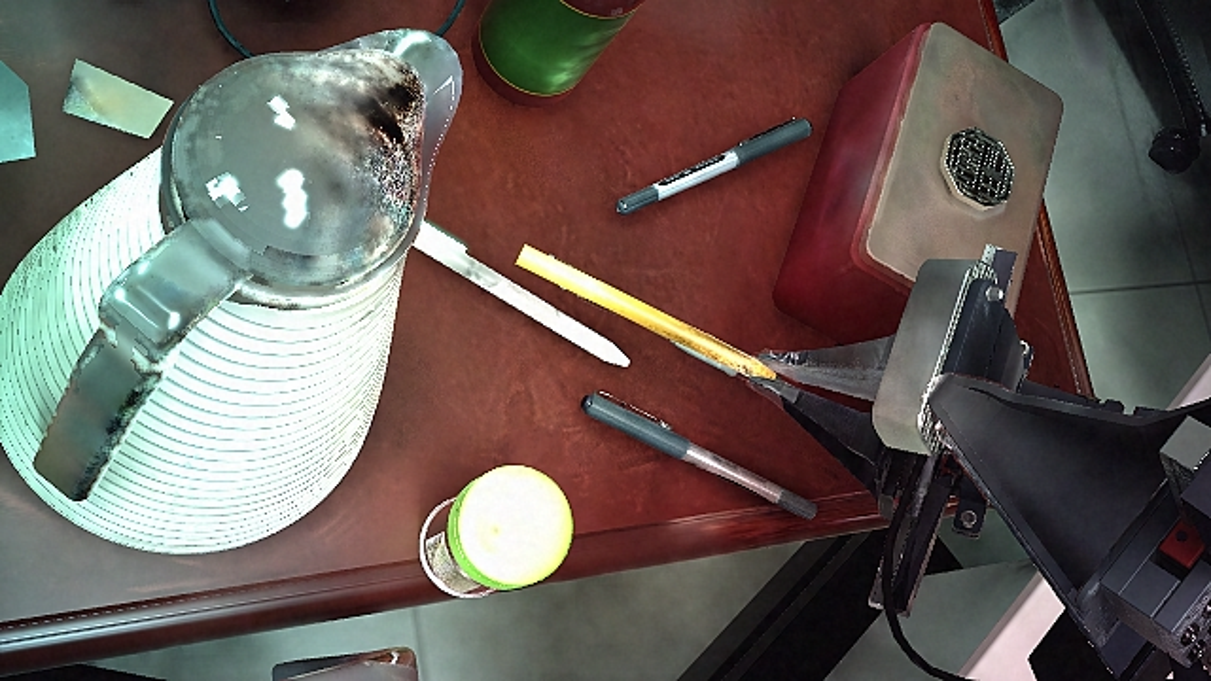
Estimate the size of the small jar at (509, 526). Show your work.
Real span ≈ 5.2 cm
Endpoints: (450, 547), (569, 507)
Span in pixels = sqrt((569 - 450)^2 + (547 - 507)^2) = 126 px
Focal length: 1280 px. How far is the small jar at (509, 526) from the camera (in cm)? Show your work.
Distance from the camera = focal length * real span / span in pixels = 1280 * 5.2 / 126 = 52.8 cm
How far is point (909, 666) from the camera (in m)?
1.116
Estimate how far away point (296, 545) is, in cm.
56.6
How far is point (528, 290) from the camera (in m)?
0.642
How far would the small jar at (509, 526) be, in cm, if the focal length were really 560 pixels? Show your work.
Distance from the camera = focal length * real span / span in pixels = 560 * 5.2 / 126 = 23.1 cm
